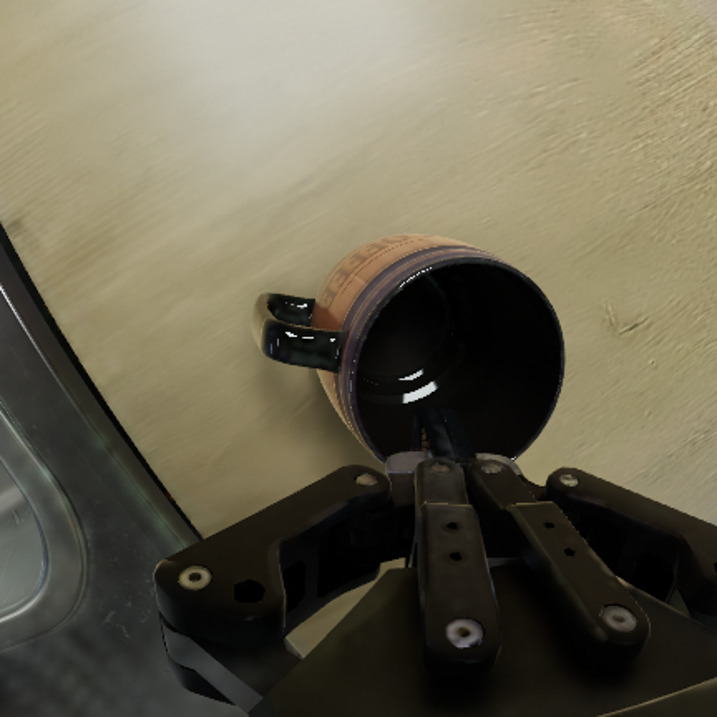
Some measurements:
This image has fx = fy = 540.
Moving straight along its axis, the tool tip reaches the level of the brown mug after 0.125 m.
Moving straight along its axis, the tool tip reaches the level of point (638, 452) after 0.154 m.
Moving straight along its axis, the tool tip reaches the level of point (445, 178) after 0.133 m.
Centering the claw on the brown mug means moving it 0.023 m right and 0.008 m up.
In its own frame, the gripper should go toward point (638, 452) by 0.191 m right and 0.095 m down.
